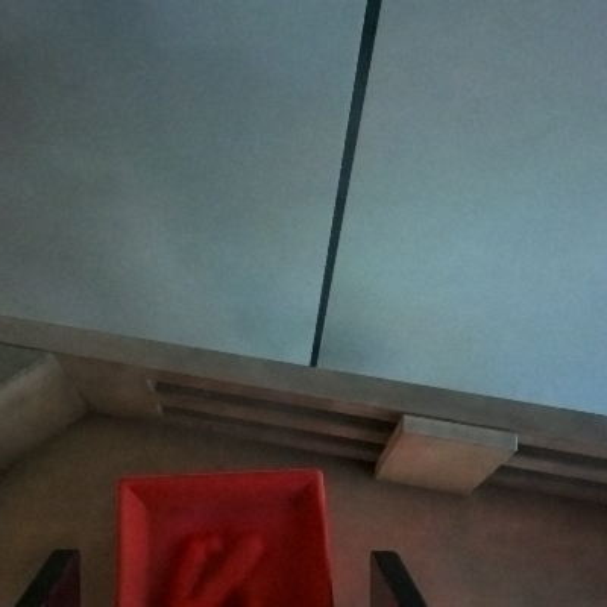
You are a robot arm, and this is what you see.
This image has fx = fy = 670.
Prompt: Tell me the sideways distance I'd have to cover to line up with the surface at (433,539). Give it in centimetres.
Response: right: 6.6 centimetres

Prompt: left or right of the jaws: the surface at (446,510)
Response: right

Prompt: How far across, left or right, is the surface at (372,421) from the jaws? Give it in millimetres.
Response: right: 44 millimetres

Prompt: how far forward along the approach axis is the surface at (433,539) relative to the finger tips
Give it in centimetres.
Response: roughly 3.4 centimetres

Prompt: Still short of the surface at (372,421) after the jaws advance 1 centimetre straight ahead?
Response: yes

